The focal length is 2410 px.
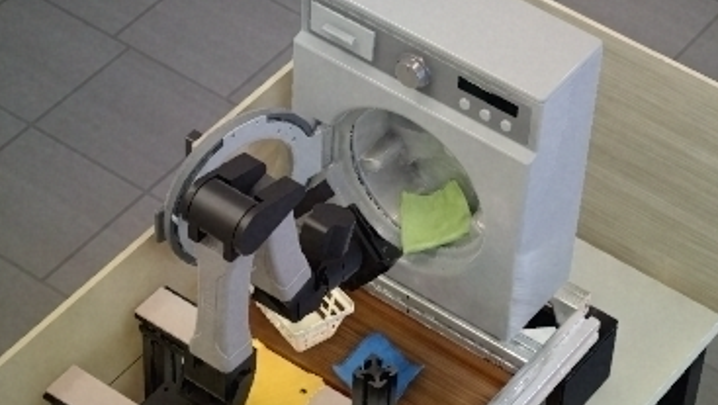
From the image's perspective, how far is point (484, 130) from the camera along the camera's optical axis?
10.071 ft

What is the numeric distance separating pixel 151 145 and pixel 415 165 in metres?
1.537

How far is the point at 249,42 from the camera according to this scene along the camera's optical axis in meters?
5.068

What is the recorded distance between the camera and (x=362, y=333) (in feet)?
10.948

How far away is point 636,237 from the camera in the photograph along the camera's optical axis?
3.579 m

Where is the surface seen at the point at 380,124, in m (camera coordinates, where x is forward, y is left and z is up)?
(3.339, -0.030, 0.109)

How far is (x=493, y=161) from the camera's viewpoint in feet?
10.077

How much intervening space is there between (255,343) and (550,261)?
16.57 inches

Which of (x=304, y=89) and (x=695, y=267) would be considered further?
(x=695, y=267)

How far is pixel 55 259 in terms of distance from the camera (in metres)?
4.613

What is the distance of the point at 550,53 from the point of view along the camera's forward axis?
3032mm

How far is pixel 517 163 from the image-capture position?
119.87 inches

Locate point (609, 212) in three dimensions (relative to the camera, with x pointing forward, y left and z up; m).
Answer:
(3.584, -0.373, -0.015)

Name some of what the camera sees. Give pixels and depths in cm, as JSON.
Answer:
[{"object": "washing machine soap drawer", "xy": [347, 36], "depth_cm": 311.9}, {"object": "green cloth", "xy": [427, 225], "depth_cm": 333.1}]

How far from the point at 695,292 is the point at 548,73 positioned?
0.686 meters

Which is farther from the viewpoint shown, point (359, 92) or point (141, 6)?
point (141, 6)

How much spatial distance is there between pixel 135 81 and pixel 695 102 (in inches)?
74.14

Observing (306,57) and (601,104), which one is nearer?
(306,57)
